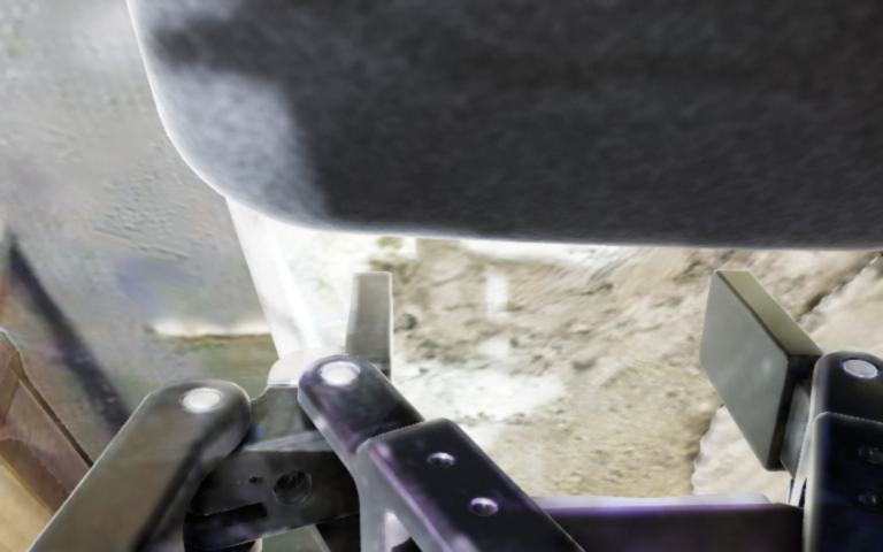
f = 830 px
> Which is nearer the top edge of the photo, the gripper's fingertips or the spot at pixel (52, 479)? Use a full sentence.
The gripper's fingertips are closer to the top edge than the spot at pixel (52, 479).
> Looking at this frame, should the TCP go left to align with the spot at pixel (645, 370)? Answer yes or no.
No.
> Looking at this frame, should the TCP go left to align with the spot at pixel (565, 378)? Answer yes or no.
No.
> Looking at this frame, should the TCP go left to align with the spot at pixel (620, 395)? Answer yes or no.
No.
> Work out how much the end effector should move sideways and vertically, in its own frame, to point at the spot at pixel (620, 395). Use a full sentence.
It's 4.2 cm right and 7.1 cm down in the gripper's frame.
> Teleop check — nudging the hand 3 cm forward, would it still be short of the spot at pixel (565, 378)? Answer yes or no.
Yes.
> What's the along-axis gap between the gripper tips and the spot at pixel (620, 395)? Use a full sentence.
The axial distance from the jaws to the spot at pixel (620, 395) is 7.8 cm.
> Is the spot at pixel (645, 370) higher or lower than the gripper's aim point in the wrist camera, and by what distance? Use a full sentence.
The gripper's vertical error to the spot at pixel (645, 370), expressed in its own frame, is 5.9 cm down.
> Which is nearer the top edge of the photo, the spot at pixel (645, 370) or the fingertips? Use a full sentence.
The fingertips are closer to the top edge than the spot at pixel (645, 370).
